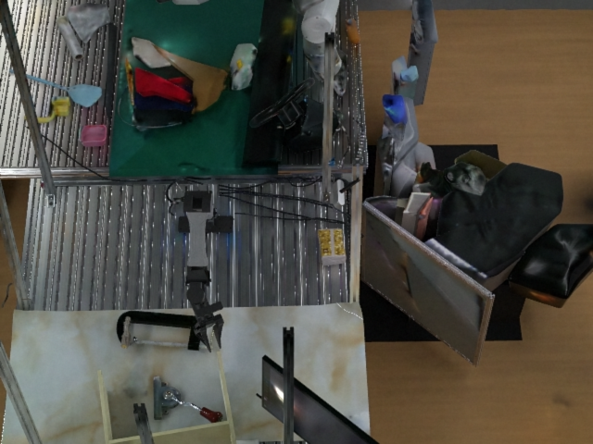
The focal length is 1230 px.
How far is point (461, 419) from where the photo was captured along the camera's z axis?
15.978ft

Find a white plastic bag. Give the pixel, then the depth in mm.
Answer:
(246, 67), 4890 mm

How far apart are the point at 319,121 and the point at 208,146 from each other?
17.26 inches

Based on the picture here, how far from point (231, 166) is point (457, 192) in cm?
89.3

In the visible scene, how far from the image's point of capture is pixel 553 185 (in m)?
4.842

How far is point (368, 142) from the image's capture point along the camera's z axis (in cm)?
560.7

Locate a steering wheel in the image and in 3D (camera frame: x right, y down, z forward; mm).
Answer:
(298, 121), at (9, -377, 4622)

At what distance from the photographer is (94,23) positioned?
503.4cm

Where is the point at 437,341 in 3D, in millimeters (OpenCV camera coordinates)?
(580, 493, 5057)

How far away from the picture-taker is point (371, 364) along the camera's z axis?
499.7 centimetres

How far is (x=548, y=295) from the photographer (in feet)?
15.414

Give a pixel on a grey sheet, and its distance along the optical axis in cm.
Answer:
(89, 18), 504.7 cm

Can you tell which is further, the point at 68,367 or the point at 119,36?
the point at 119,36

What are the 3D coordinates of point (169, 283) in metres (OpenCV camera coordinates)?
(-0.449, 0.217, 4.345)

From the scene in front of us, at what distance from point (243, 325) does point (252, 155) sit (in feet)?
2.451

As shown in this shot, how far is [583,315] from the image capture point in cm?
512.8

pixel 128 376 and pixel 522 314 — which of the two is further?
pixel 522 314

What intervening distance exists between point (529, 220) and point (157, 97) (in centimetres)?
152.1

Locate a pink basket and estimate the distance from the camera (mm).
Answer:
[87,136], 4741 mm

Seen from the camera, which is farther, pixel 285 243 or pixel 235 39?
pixel 235 39

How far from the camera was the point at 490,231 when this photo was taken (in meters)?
4.695
